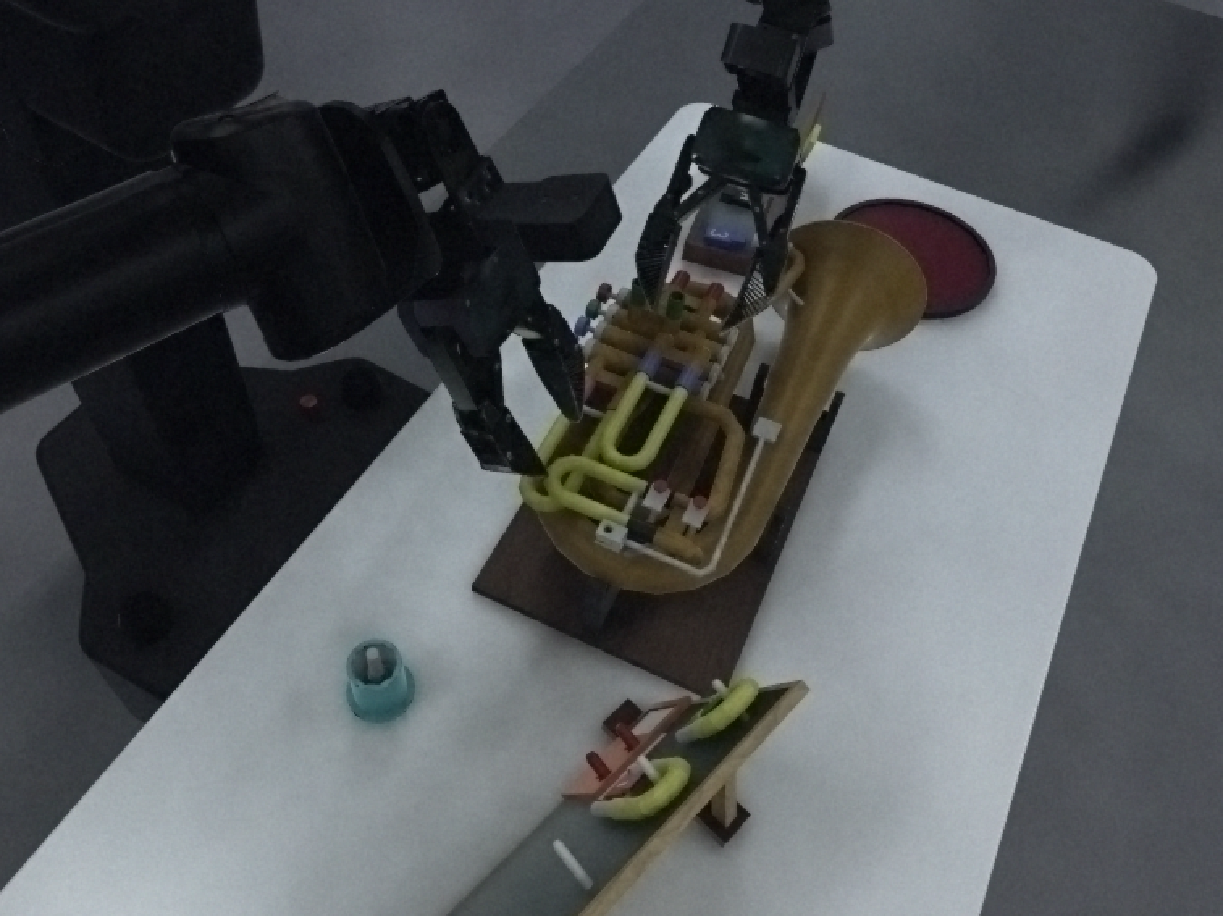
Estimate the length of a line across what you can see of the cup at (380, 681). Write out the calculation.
Actual size ≈ 6.9 cm
Endpoints: (380, 639), (380, 723)
Size in pixels = 723 - 639 = 84 px
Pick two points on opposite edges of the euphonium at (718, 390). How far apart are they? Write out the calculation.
Actual size ≈ 22.9 cm
Endpoints: (592, 298), (802, 452)
Size in pixels = √((802 - 592)² + (452 - 298)²) = 260 px
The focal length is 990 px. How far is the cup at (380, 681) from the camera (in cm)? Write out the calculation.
Depth = focal length × actual size / size in pixels = 990 × 6.9 / 84 = 81.3 cm
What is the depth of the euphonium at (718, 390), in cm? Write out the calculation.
Depth = focal length × actual size / size in pixels = 990 × 22.9 / 260 = 87.2 cm
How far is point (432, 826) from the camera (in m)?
0.734
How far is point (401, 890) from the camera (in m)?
0.706
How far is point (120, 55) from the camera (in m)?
0.761
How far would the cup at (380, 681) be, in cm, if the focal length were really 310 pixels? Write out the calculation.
Depth = focal length × actual size / size in pixels = 310 × 6.9 / 84 = 25.5 cm
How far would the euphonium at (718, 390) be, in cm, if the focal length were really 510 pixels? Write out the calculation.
Depth = focal length × actual size / size in pixels = 510 × 22.9 / 260 = 44.9 cm
